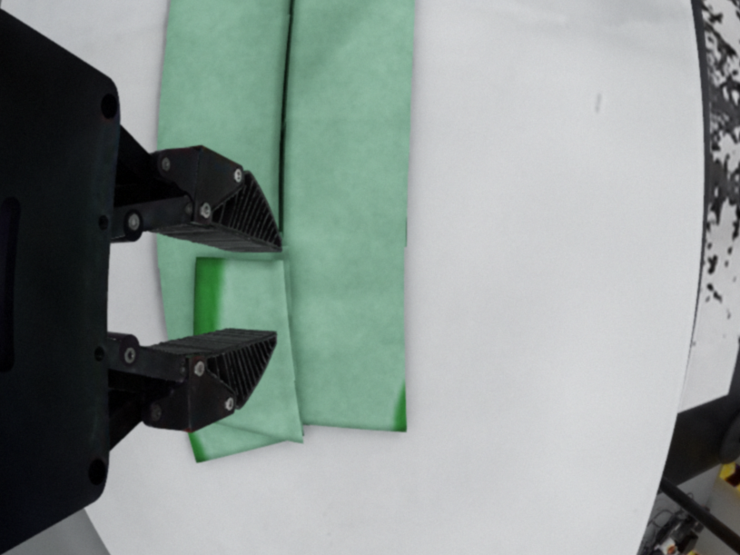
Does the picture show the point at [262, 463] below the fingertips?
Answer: Yes.
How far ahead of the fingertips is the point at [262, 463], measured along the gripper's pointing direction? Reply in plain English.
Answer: 10 cm in the pointing direction.
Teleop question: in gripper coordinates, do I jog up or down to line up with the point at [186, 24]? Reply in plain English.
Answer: You'd move up.
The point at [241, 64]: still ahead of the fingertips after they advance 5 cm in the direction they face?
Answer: no
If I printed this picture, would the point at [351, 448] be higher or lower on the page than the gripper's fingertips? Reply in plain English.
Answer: The point at [351, 448] is lower in the picture.
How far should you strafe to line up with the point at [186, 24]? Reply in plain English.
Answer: Should be 7 cm left.
